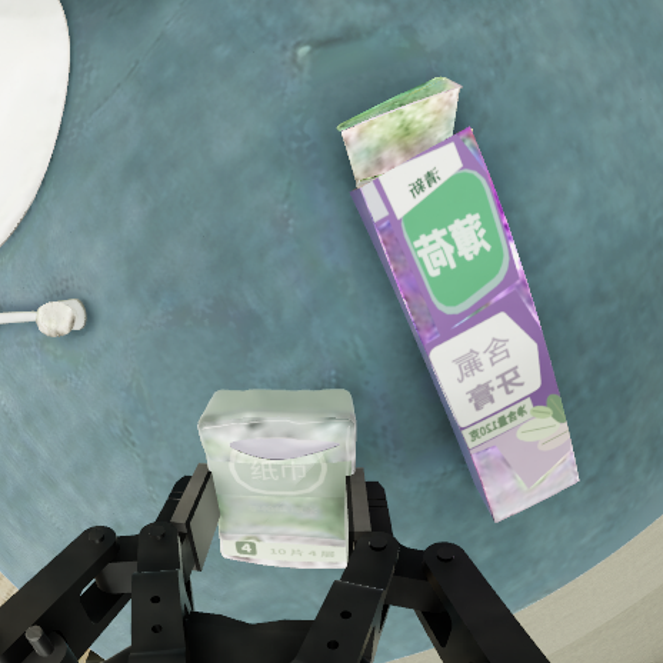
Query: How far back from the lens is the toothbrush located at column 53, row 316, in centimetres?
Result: 19.8 cm
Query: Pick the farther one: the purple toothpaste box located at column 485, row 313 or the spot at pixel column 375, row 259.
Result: the spot at pixel column 375, row 259
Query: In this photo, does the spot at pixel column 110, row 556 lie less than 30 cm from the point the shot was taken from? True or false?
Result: true
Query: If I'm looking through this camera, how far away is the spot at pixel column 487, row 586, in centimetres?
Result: 9.4 cm
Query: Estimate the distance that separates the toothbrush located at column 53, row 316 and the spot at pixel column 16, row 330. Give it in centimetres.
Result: 4.9 cm
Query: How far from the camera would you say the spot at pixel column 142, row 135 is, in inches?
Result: 7.4 in
